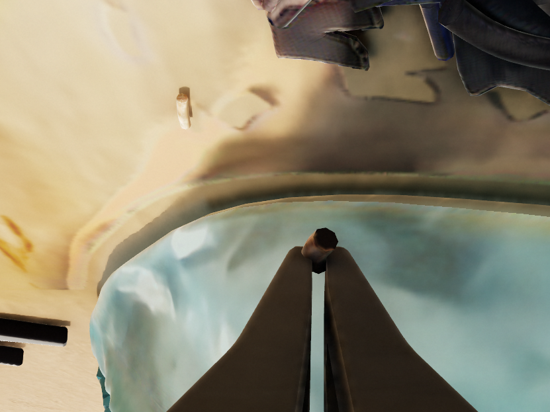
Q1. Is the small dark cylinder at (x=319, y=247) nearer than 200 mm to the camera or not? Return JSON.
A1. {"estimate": true}

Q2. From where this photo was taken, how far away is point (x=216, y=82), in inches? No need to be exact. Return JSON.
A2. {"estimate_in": 5}

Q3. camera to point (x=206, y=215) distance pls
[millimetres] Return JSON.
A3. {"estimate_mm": 158}

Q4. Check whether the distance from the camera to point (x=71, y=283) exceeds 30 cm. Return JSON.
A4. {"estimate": false}

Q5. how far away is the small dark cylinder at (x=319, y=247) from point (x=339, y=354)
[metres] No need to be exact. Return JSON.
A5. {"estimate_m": 0.02}

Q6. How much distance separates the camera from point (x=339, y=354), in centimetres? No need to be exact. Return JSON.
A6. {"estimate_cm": 8}

